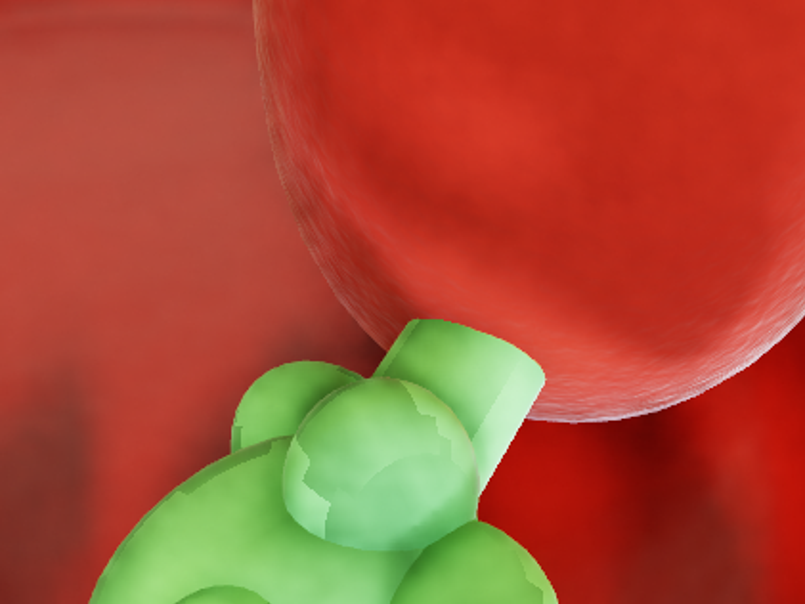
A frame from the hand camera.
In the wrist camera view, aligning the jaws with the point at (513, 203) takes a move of 1 centimetre to the right and 3 centimetres up.
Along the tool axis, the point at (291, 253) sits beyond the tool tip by 7 centimetres.
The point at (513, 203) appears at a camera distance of 9 centimetres.
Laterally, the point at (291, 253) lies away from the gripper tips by 3 centimetres to the left.
